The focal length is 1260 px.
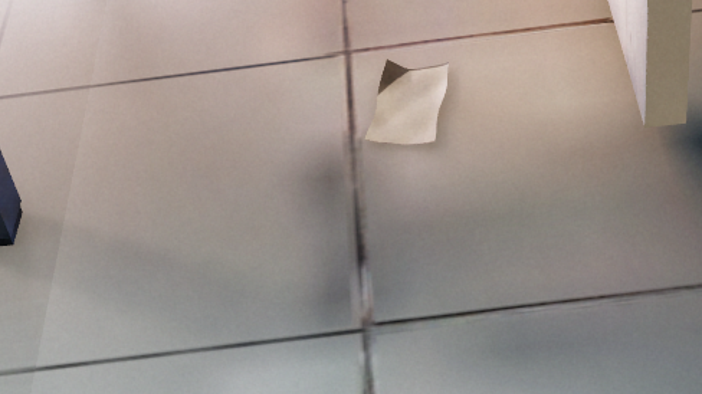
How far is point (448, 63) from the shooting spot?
107.1 centimetres

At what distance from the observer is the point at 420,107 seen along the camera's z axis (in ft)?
3.401

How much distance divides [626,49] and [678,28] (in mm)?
119

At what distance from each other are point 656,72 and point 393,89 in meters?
0.232

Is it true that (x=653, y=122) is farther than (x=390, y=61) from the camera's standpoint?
No

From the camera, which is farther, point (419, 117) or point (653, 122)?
point (419, 117)

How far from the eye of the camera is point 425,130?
101.4 centimetres

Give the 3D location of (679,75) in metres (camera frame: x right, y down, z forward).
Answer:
(0.242, -0.090, 0.923)

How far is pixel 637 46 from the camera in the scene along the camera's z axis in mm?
949

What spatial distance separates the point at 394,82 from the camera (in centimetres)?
106.2

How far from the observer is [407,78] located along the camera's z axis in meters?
1.069

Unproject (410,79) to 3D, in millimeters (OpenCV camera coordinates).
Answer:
(50, -99, 1066)

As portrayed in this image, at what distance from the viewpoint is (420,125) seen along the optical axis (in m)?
1.019

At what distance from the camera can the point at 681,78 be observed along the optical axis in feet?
3.035

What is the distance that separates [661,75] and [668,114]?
3.9cm

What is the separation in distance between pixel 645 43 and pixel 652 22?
0.026 meters

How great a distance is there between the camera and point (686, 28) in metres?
0.894

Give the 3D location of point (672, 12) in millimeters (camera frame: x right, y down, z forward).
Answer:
(227, -130, 885)

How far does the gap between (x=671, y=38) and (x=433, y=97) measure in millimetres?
218

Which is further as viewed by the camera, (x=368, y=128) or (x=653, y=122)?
(x=368, y=128)

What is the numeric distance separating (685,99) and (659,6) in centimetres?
9.1
